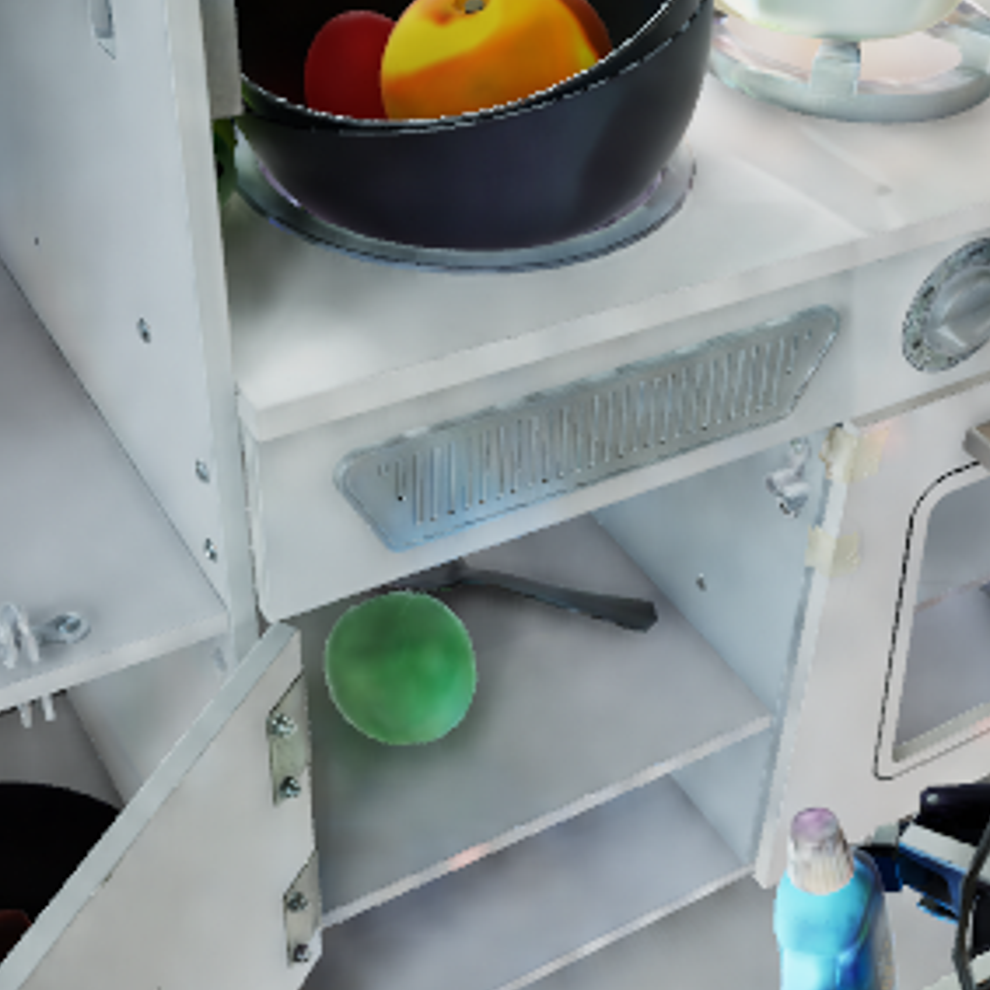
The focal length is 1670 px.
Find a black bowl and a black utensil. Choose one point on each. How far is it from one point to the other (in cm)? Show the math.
Black bowl: pixel (481, 183), depth: about 51.2 cm
Black utensil: pixel (435, 578), depth: about 80.1 cm
Gap in the image plane: about 14.3 cm
Depth gap = 80.1 - 51.2 = 28.9 cm
Total distance = sqrt(gap in the image plane^2 + depth gap^2) = sqrt(14.3^2 + 28.9^2) = 32.2 cm
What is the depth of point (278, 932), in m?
0.600
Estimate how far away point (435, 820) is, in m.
0.697
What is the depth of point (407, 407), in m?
0.506
